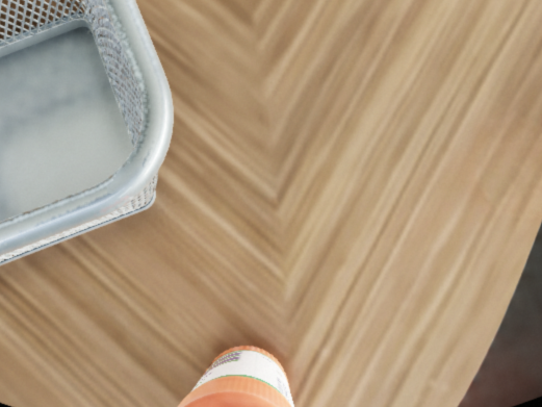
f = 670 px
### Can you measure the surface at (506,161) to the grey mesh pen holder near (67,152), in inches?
5.7 in

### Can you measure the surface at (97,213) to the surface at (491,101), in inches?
6.2 in

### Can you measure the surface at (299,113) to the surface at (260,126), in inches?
0.5 in

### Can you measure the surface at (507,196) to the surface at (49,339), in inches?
6.1 in

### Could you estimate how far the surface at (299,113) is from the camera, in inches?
8.8 in

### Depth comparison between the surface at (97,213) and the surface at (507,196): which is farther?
the surface at (507,196)

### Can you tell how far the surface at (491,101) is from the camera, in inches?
8.8 in

